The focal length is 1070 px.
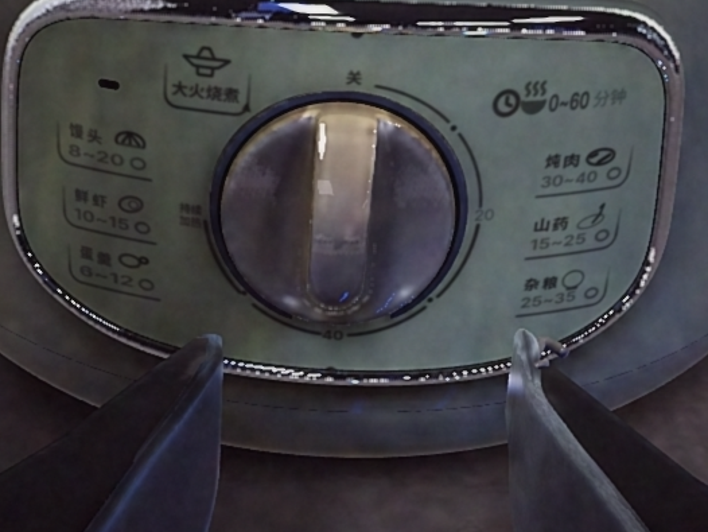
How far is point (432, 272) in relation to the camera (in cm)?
17.8

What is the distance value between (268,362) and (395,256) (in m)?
0.033

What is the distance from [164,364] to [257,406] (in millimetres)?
87

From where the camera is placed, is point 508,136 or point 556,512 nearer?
point 556,512

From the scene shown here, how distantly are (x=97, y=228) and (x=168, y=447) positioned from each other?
0.088 metres

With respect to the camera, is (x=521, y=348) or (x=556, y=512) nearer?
(x=556, y=512)

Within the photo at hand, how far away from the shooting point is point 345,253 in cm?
16.3

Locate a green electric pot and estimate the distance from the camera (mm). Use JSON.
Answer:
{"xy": [458, 158], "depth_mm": 172}

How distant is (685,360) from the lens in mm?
233

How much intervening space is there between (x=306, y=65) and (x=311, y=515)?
0.360 ft

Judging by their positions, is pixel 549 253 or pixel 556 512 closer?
pixel 556 512

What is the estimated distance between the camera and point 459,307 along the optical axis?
18.6 cm

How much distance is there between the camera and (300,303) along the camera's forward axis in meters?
0.179

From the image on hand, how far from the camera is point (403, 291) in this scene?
179 mm

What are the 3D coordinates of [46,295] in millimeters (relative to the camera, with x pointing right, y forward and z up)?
(-60, 209, -6)

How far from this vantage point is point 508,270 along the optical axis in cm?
18.4

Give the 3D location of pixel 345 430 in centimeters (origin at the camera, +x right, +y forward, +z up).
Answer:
(-0.2, 21.1, -3.2)

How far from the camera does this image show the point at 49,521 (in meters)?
0.086
